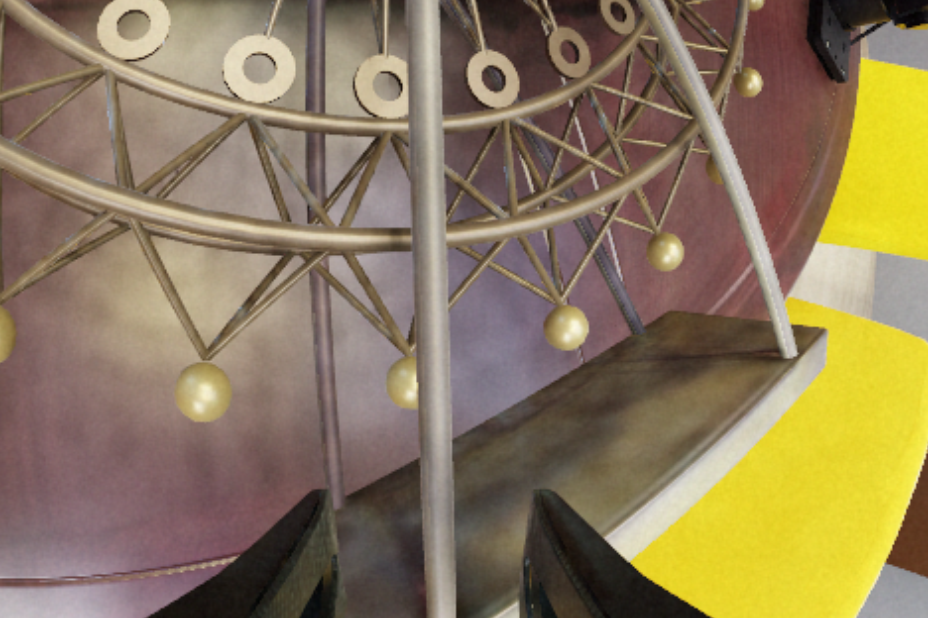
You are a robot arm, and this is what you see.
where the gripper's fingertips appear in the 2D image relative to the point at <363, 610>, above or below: Above.
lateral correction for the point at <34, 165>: Left.
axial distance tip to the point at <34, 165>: 1.2 cm.
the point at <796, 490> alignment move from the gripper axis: 29.6 cm right, then 20.8 cm down.
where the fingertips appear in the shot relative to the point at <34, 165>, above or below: Below.
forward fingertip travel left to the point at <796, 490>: 20.6 cm.
